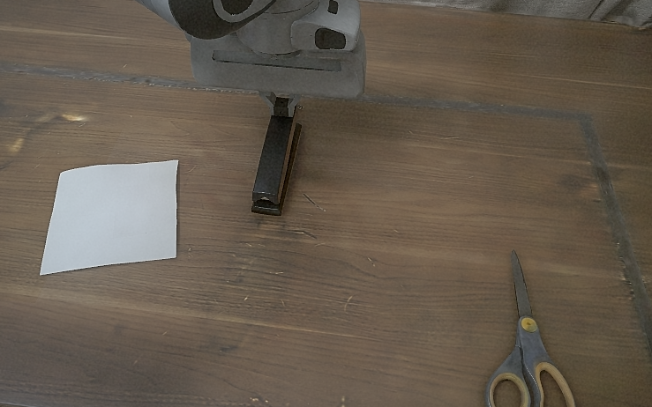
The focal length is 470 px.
Give the range difference of the white square sheet seen at (96, 214) relative to the point at (606, 360). Reply in plain English. Just about 9 cm.
Give the range difference of the black stapler seen at (269, 173) relative to the scissors seen at (524, 356). Reply in plain English. Just about 9 cm.
Give the range difference of the point at (558, 187) relative to the point at (489, 359). Reply in plain English. Just about 14 cm.
Give the range difference of the point at (559, 148) relative to the point at (315, 77). Reply in plain English. Just about 13 cm.
